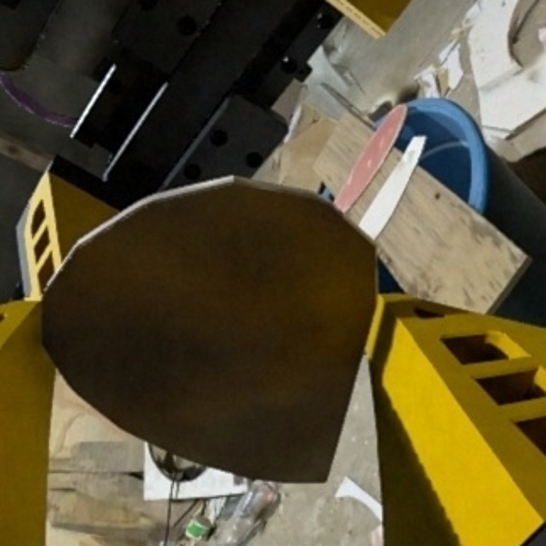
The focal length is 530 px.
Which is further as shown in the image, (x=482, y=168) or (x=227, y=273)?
(x=482, y=168)

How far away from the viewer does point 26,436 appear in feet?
0.254

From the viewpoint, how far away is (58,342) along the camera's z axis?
8.5 cm

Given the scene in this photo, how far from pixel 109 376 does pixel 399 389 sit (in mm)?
51

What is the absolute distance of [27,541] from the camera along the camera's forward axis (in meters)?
0.072

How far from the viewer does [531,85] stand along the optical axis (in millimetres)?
789

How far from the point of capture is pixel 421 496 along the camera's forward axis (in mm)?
69

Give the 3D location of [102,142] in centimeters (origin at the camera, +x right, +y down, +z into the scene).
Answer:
(-6.4, -4.8, 18.4)

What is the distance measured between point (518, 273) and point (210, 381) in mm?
343

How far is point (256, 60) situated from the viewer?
0.172 m

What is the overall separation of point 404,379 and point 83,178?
0.420ft

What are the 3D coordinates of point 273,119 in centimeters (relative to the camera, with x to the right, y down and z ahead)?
(0.0, -5.1, 17.0)

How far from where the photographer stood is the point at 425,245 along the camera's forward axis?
482 millimetres

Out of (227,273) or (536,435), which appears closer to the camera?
(536,435)

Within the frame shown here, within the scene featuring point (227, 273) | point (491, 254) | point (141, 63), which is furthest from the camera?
point (491, 254)

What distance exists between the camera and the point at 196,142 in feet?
0.574

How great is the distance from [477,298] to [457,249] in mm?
58
